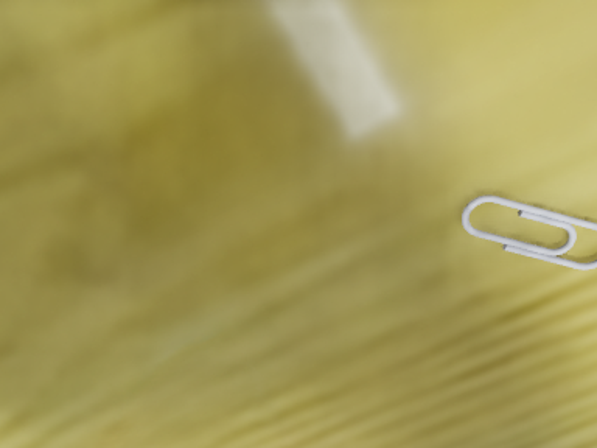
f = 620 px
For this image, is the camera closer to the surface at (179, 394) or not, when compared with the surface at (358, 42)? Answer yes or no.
No
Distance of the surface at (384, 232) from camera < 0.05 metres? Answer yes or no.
No
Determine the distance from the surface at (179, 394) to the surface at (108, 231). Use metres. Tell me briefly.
Looks like 0.038 metres.
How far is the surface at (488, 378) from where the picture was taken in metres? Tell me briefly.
Estimated at 0.125 metres.
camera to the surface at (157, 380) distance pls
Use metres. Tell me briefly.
Approximately 0.121 metres.
